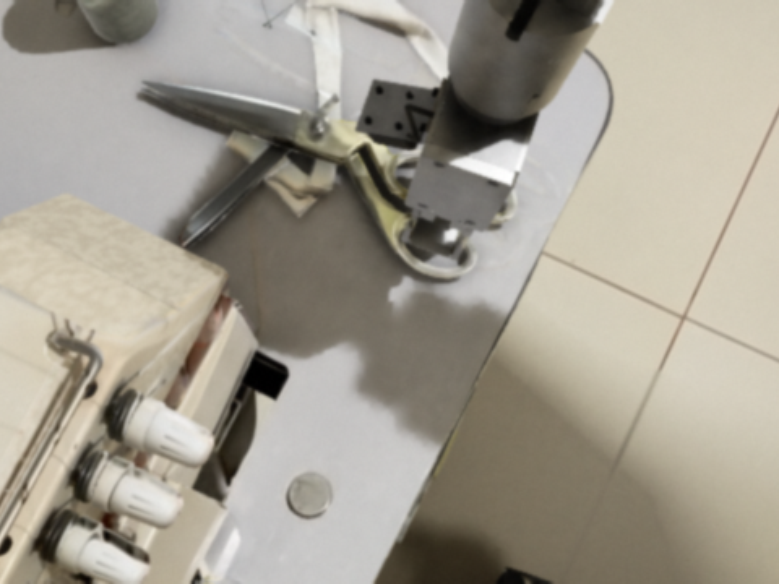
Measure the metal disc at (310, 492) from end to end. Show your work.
True span ~ 2.6 cm
Edge pixels: (292, 511), (325, 478)
Apparent span = sqrt((325 - 292)**2 + (511 - 478)**2) = 47 px
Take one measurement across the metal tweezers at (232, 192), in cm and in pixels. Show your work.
True span ~ 8.4 cm
Edge pixels: (181, 243), (279, 146)
Apparent span = sqrt((279 - 181)**2 + (243 - 146)**2) = 138 px
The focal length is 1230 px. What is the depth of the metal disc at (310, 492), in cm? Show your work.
Distance from the camera = focal length * true span / apparent span = 1230 * 2.6 / 47 = 68.0 cm
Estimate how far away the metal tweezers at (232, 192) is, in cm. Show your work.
Distance from the camera = focal length * true span / apparent span = 1230 * 8.4 / 138 = 74.9 cm
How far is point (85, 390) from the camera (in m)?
0.49
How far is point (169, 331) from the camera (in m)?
0.56
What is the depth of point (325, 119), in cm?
73.6
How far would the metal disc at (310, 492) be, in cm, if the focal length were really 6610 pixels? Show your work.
Distance from the camera = focal length * true span / apparent span = 6610 * 2.6 / 47 = 365.7 cm
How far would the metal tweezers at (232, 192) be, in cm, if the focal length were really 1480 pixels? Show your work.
Distance from the camera = focal length * true span / apparent span = 1480 * 8.4 / 138 = 90.1 cm
